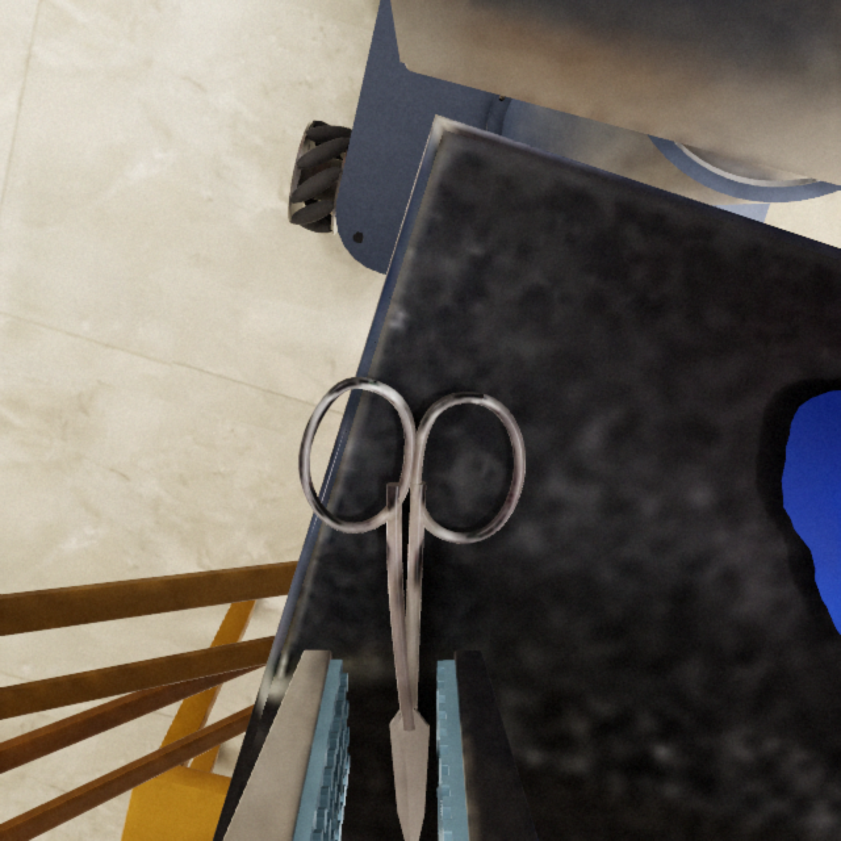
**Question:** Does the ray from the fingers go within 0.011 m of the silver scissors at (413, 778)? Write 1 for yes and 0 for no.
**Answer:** 0

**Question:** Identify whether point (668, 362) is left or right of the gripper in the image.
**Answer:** It's right for point (668, 362).

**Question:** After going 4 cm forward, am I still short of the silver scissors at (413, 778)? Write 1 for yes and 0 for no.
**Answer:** 0

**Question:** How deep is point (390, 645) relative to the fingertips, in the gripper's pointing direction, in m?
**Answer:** About 0.024 m, forward only.

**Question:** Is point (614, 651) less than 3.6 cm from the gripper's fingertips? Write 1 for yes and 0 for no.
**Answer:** 0

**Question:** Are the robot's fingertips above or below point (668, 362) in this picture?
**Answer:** The robot's fingertips appear below point (668, 362) in the picture.

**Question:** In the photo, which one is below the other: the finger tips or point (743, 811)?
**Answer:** In the photo, point (743, 811) is below the finger tips.

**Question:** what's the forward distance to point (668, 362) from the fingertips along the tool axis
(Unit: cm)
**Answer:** It's 2.4 cm.

